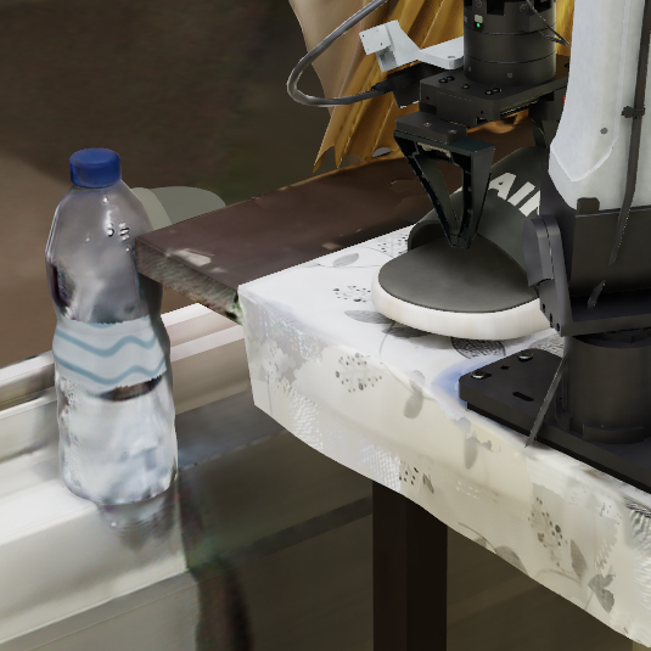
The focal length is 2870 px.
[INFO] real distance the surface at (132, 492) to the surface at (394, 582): 0.2 m.
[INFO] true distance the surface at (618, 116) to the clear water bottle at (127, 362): 0.5 m.
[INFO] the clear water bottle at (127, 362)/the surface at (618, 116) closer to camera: The surface at (618, 116).
